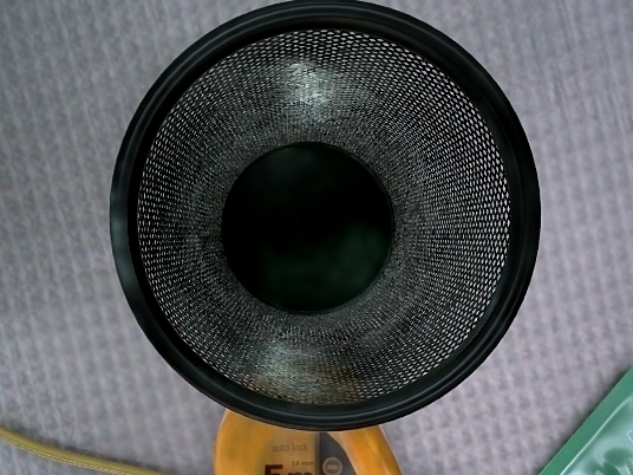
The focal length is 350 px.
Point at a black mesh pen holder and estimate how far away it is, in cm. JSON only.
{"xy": [321, 201], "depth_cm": 15.8}
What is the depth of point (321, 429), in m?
0.069
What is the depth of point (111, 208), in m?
0.067
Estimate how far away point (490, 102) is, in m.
0.067
